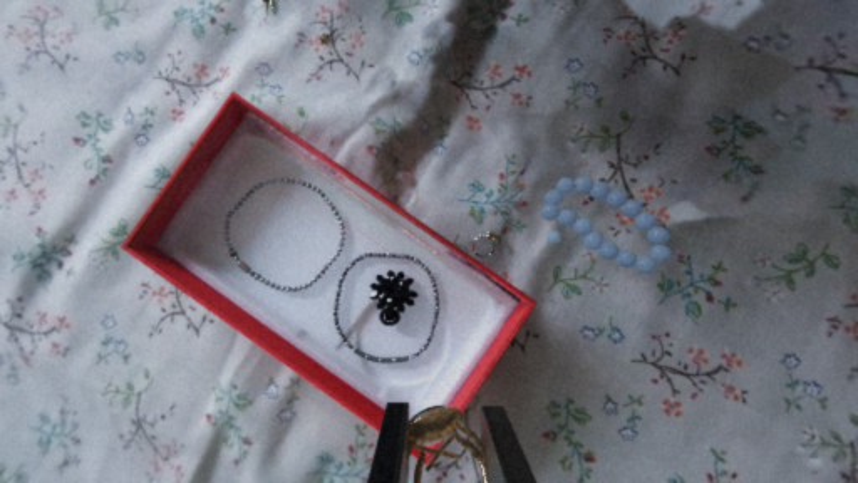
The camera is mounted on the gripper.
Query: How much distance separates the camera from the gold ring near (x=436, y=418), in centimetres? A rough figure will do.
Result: 8 centimetres
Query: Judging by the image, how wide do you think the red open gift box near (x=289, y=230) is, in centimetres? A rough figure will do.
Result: 9 centimetres
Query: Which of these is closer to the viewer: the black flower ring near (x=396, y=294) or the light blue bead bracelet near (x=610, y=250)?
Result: The black flower ring
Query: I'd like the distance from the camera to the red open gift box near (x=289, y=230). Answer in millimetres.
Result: 163 millimetres
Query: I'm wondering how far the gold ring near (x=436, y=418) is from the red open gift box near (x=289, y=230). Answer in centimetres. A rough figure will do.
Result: 13 centimetres
